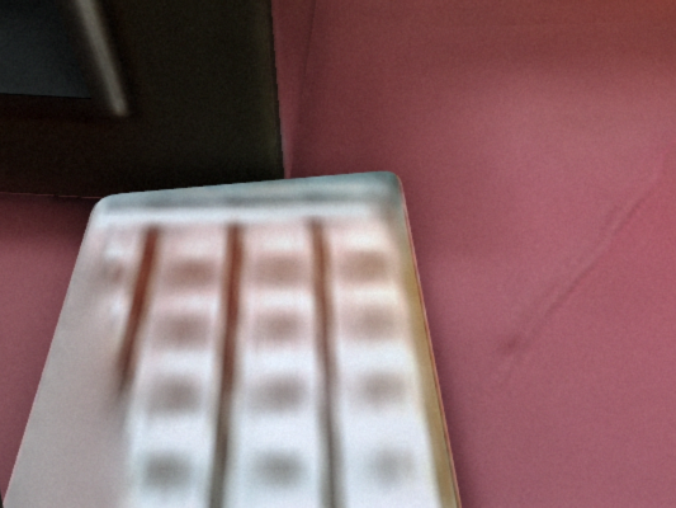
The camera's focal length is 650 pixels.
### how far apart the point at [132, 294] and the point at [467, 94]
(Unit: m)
Around 0.129 meters.

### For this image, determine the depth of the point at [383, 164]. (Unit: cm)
Around 19.4 centimeters.

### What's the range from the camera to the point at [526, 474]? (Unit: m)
Around 0.141 meters.

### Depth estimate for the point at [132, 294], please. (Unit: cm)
Around 14.0 centimeters.

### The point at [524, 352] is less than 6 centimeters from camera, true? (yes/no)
No.

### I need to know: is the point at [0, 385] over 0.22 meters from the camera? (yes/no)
No.

